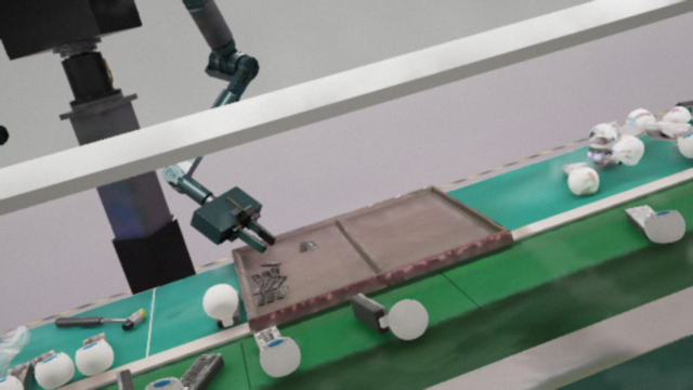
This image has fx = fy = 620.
<question>So how far away from us is the tray at <318, 280> in this picture (m)?</question>
<answer>about 1.29 m</answer>
<question>camera to the point at <350, 235> distance pls
(Unit: m)</question>
<answer>about 1.44 m</answer>
<question>How far would I have to move to get from the white round-headed gadget at <672, 225> to the tray at <318, 280> in a straight line (m)?</question>
<answer>about 0.67 m</answer>
